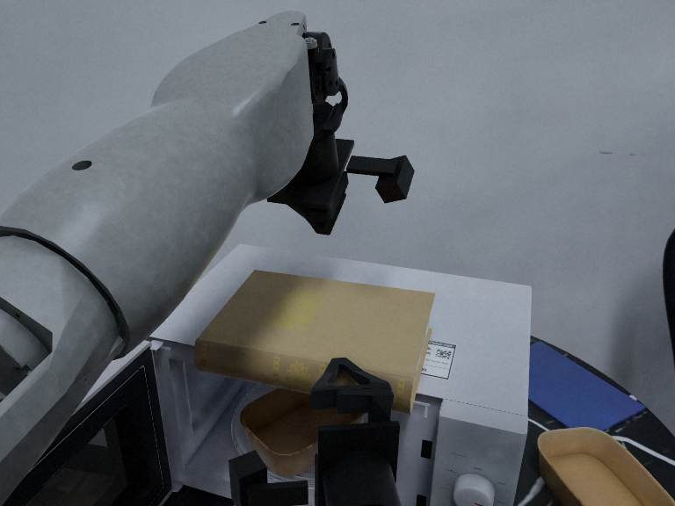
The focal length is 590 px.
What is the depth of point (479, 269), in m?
1.242
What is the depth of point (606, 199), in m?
1.129
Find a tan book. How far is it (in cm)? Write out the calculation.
Position in the image: (363, 325)
Endpoints: (218, 311), (426, 354)
Size in pixels = √((426 - 218)² + (354 - 311)²) = 212 px
Real size ≈ 22.9 cm
Distance from the camera = focal length × real size / size in pixels = 590 × 22.9 / 212 = 63.7 cm
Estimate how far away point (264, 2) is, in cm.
111.2
